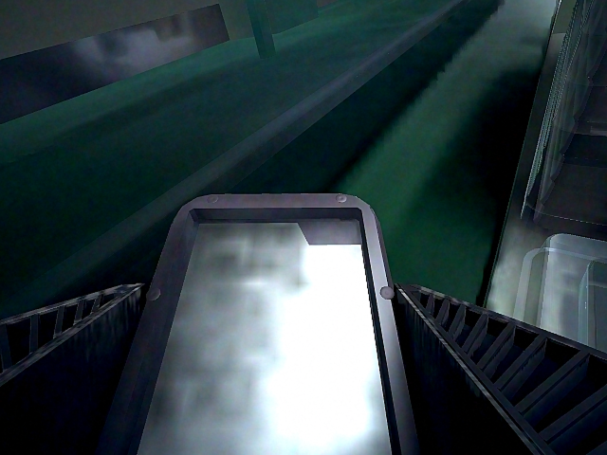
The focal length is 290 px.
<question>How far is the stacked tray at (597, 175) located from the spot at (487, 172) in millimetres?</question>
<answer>146 mm</answer>
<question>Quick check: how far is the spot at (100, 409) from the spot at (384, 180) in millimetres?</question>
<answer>302 mm</answer>
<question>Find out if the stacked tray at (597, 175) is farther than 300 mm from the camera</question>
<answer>No</answer>
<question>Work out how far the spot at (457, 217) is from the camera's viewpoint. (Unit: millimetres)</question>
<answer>250 mm</answer>
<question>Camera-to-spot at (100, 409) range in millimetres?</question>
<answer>48 mm</answer>
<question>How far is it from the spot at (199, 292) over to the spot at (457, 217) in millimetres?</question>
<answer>243 mm</answer>
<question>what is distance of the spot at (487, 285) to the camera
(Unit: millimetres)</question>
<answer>196 mm</answer>
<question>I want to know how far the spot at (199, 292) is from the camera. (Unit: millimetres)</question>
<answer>64 mm</answer>
